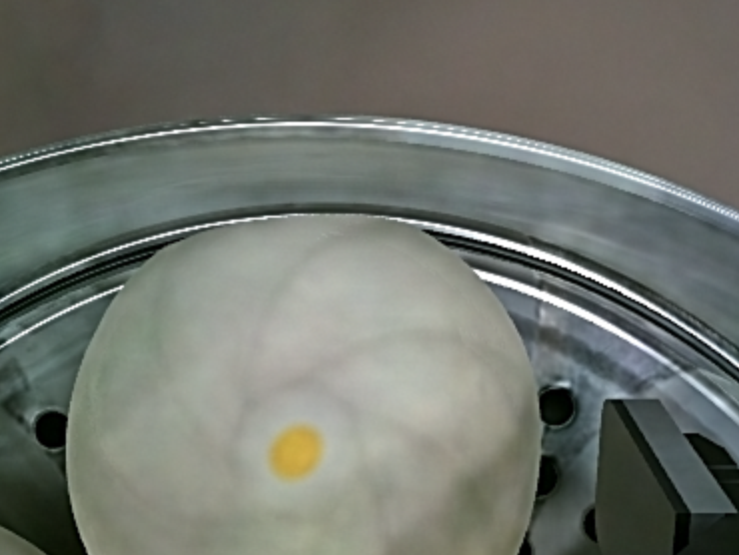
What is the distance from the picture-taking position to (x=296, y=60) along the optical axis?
0.35 metres

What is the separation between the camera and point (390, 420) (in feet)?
0.54

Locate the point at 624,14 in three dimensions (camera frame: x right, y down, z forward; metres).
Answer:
(0.078, -0.080, 0.350)

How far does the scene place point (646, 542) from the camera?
0.13 metres

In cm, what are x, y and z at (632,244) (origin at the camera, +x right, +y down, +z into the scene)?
(3.9, -0.5, 16.9)

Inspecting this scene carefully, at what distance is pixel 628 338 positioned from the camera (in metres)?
0.21

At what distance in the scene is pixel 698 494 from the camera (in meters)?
0.12

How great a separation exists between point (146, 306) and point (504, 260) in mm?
68

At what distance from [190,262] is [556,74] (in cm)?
20.2

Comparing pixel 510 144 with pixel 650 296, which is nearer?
pixel 510 144

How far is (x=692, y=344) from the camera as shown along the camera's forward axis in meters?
0.20

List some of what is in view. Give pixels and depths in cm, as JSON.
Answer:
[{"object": "white bun", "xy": [226, 478], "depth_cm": 16.3}]

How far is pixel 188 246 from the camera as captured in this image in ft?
0.58

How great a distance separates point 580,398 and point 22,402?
0.341 feet

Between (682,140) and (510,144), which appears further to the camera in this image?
(682,140)

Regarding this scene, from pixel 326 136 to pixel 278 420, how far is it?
4.8cm

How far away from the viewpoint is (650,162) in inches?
13.59
